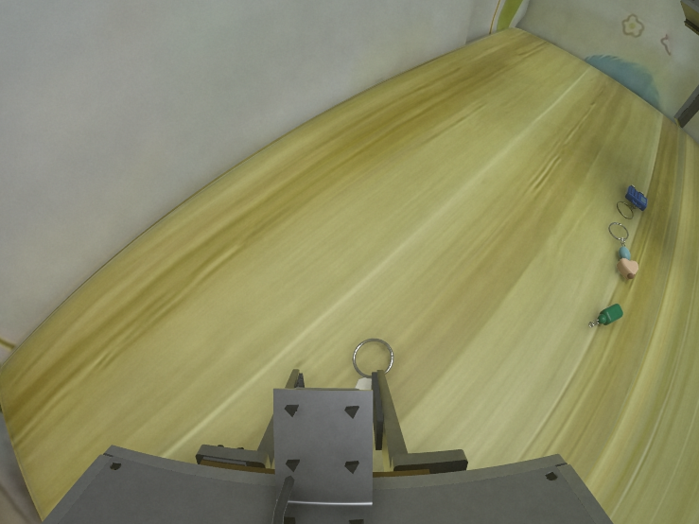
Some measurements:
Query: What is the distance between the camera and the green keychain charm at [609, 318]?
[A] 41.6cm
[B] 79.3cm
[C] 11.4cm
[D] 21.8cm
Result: D
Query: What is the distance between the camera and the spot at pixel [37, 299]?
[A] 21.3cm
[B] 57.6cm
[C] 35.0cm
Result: A
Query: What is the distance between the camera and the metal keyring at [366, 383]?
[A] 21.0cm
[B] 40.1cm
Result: A
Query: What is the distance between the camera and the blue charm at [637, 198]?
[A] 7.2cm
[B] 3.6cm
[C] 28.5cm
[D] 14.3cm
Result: C
